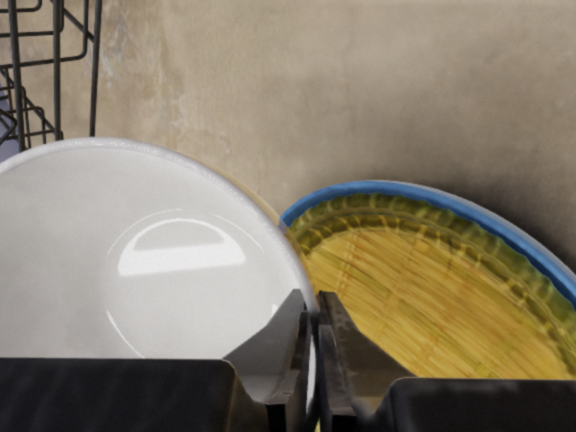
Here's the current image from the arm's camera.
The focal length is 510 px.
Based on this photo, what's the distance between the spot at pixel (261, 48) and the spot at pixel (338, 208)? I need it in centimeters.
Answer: Around 9.9 centimeters.
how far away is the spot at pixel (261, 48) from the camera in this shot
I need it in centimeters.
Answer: Around 26.0 centimeters.
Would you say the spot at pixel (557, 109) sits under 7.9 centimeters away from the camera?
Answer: No.
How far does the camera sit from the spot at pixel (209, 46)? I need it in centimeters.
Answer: Around 28.8 centimeters.
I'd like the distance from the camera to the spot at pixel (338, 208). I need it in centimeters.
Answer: Around 21.7 centimeters.
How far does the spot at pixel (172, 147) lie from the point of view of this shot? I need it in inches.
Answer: Around 13.8 inches.
